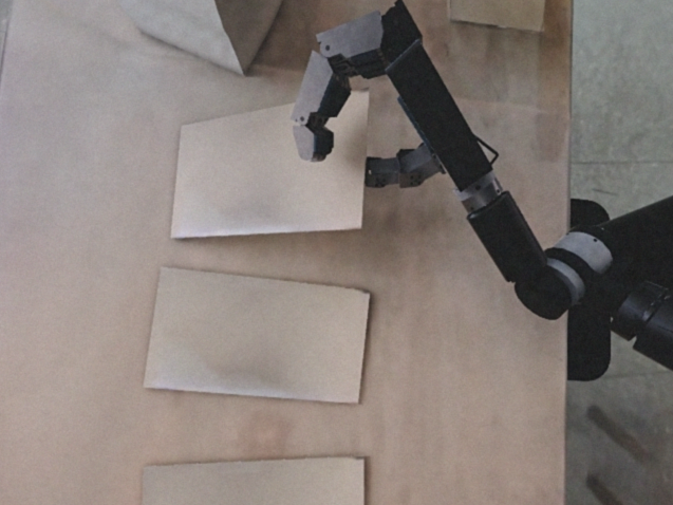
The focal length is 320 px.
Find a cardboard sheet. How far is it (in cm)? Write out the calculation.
Position in the image: (310, 343)
Opposite edges: (152, 327), (363, 349)
Span in the image = sqrt((363 - 152)^2 + (349 - 327)^2) = 212 px
Actual span: about 31.1 cm
Depth = focal length * actual span / span in the image = 320 * 31.1 / 212 = 46.9 cm
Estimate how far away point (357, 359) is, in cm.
50.0
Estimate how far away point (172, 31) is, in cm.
47.8
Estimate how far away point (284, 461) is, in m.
0.476
